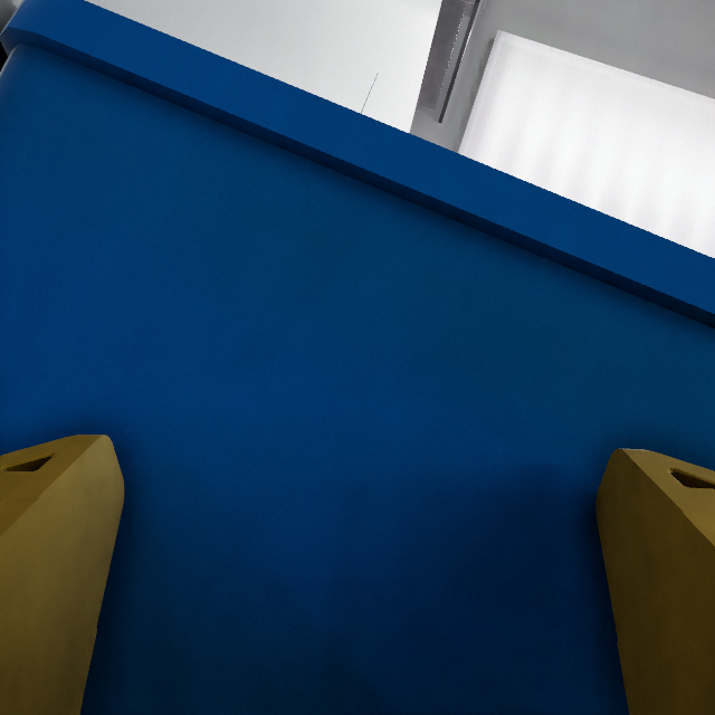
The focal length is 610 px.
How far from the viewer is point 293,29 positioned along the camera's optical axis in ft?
1.023

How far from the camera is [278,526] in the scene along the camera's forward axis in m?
0.101

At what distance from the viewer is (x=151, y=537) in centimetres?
10.1

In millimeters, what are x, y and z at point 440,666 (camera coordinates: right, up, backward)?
(13, -50, -98)

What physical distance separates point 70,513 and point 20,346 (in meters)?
0.038

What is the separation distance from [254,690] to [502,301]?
3.01 inches

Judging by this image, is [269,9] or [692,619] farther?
[269,9]

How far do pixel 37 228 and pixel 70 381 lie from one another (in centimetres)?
2.9

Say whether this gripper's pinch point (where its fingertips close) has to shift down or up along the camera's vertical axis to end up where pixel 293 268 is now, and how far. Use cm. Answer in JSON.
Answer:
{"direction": "up", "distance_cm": 3.2}

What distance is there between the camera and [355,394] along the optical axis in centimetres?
10.5

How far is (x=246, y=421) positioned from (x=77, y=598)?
0.117ft

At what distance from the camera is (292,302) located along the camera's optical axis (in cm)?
10.7

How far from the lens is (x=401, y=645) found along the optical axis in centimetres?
9.9

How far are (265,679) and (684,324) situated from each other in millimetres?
93

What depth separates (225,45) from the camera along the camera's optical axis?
234 mm

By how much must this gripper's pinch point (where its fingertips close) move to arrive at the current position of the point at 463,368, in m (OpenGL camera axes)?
(0.018, 0.014, -0.009)

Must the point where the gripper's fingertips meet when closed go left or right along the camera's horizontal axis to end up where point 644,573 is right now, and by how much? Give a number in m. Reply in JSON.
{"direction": "right", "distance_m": 0.038}

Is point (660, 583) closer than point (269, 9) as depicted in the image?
Yes

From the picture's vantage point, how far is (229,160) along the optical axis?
0.111 metres

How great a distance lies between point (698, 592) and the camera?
69 millimetres

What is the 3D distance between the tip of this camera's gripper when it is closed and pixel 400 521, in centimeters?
1.3

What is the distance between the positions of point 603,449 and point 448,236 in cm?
4.6

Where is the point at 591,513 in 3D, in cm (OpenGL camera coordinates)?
(3.9, -2.6, -10.2)

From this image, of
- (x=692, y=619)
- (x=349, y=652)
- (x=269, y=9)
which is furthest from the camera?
(x=269, y=9)

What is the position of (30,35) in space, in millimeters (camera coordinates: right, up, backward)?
(-60, 59, -113)

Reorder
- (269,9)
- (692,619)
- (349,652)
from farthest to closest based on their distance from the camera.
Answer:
(269,9)
(349,652)
(692,619)
